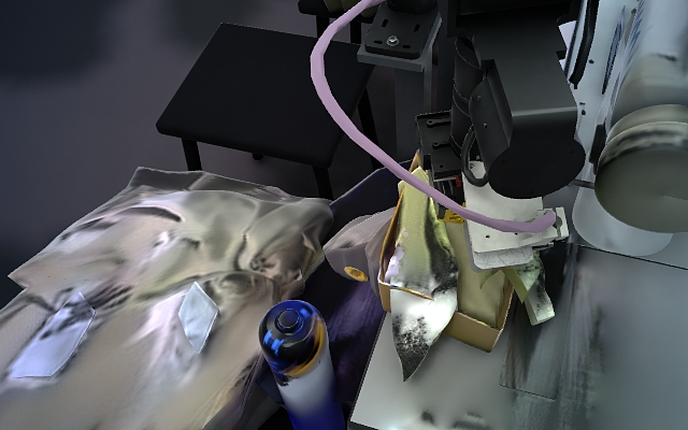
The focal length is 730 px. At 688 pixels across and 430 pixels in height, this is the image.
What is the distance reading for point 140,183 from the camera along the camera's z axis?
1145 mm

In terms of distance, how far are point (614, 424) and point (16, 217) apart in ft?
5.045

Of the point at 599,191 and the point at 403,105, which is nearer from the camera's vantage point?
the point at 599,191

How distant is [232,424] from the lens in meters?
0.872

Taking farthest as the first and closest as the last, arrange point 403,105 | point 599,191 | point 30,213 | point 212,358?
point 30,213
point 403,105
point 212,358
point 599,191

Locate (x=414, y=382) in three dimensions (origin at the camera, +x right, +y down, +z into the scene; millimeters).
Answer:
(62, 146, 636)

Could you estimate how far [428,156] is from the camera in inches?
21.19

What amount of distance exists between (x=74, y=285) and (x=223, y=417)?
27.3 centimetres

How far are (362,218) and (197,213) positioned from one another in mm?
250

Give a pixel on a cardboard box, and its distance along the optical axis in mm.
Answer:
[467,325], 634 mm

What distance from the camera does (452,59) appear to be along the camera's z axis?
1282 millimetres

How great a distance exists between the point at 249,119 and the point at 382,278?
0.708 m

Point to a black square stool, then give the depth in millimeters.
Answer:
(266, 72), 1374 millimeters

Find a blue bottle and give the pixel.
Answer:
[304,378]

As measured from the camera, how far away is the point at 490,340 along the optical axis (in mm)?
631

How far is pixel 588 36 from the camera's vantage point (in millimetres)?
416

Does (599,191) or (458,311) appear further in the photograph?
(458,311)

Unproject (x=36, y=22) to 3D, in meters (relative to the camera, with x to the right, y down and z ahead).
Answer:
(-0.932, -0.584, 2.198)

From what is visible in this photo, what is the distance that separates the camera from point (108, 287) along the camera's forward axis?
0.920 m

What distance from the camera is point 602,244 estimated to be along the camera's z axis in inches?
27.39
